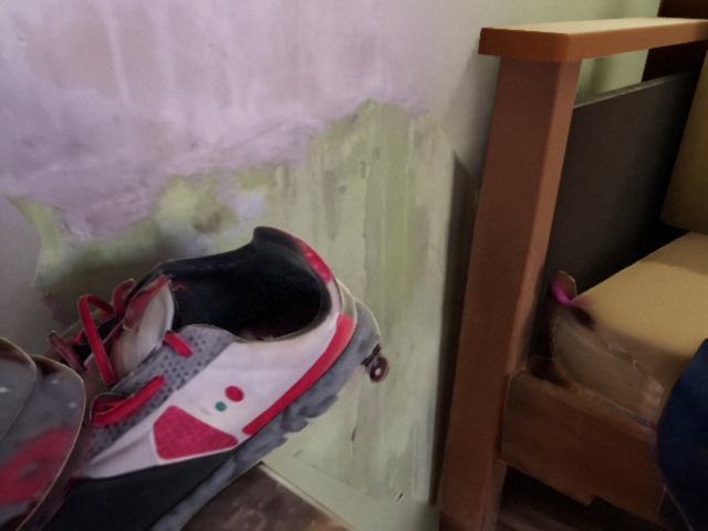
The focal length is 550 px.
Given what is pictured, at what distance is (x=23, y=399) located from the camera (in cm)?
22.0

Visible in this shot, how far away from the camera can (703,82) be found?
0.926 metres

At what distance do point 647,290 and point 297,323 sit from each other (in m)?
0.607

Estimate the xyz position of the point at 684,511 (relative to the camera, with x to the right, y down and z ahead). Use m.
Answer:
(0.410, 0.305, 0.683)

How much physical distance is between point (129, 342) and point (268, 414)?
0.085 meters

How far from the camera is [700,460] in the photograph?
61.9 cm

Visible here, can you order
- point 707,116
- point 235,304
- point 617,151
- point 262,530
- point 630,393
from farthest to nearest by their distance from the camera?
point 707,116 > point 617,151 > point 630,393 > point 235,304 > point 262,530

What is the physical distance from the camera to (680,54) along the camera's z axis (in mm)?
1021

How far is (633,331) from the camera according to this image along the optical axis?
694 millimetres

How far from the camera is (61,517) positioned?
0.240m

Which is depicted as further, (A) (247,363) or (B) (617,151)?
(B) (617,151)

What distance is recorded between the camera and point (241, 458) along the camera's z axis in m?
0.306

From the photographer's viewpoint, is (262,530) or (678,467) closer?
(262,530)

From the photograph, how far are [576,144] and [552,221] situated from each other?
0.107m

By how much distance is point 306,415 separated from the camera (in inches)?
13.69

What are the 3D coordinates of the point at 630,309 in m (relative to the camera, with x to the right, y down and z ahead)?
(0.372, 0.059, 0.742)

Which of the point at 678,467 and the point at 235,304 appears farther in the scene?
the point at 678,467

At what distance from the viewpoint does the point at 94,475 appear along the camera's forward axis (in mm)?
249

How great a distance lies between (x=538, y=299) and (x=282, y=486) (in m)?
0.594

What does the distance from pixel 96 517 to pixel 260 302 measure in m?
0.182

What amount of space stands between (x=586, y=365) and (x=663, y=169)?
52.8cm

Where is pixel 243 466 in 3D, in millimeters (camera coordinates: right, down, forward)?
(-63, 115, 315)

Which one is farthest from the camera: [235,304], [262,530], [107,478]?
[235,304]
